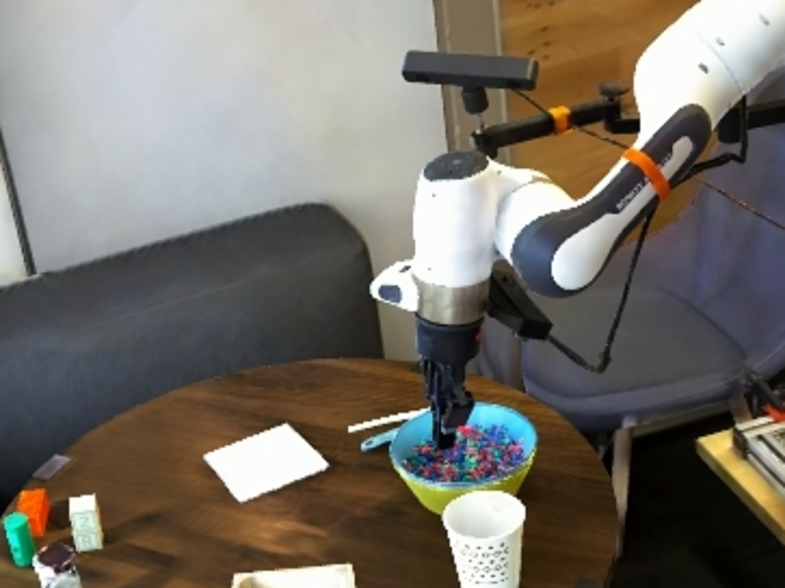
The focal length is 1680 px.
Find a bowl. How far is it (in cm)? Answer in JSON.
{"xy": [401, 450], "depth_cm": 202.5}
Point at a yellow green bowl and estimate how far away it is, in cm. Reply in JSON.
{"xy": [433, 498], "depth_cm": 195.6}
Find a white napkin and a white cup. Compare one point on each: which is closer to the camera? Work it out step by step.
White napkin: pixel (290, 461), depth: about 213.2 cm
White cup: pixel (489, 545), depth: about 176.9 cm
Comparison: 176.9 < 213.2
Closer to the camera: white cup
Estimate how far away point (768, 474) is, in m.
2.333
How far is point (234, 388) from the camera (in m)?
2.314
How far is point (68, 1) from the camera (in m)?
3.211
